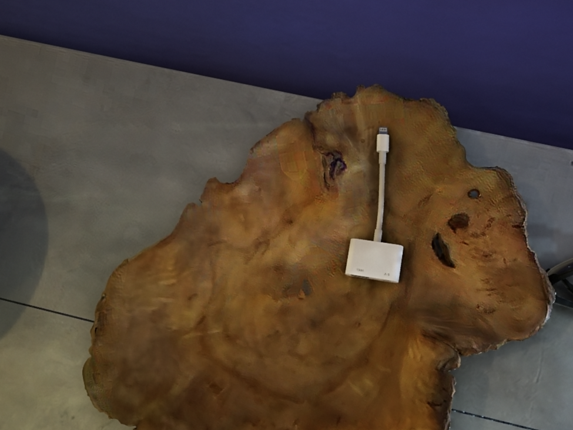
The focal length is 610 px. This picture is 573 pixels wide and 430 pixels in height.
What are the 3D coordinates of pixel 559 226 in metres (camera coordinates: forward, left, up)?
(0.466, -0.209, -0.009)

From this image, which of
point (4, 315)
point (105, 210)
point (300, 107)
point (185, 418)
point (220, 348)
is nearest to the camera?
point (185, 418)

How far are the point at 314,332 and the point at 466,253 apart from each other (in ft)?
0.390

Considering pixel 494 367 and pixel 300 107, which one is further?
pixel 300 107

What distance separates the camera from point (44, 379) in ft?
1.397

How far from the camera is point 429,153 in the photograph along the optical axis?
17.70 inches

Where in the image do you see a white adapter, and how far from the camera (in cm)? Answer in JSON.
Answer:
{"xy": [378, 265], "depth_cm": 43.1}

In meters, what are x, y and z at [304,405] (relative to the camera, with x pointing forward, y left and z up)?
(0.399, -0.012, -0.125)

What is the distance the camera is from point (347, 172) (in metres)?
0.440

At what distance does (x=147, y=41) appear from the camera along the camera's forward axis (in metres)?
0.532

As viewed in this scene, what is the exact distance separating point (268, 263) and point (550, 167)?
239mm

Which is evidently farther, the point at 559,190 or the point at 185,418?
the point at 559,190

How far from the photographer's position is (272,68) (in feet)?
1.740

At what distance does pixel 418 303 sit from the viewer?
1.394 feet

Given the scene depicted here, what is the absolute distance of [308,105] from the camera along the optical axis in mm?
510

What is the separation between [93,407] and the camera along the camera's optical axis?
16.47 inches

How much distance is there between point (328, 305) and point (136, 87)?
0.814ft

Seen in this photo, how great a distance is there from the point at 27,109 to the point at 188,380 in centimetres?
27.3
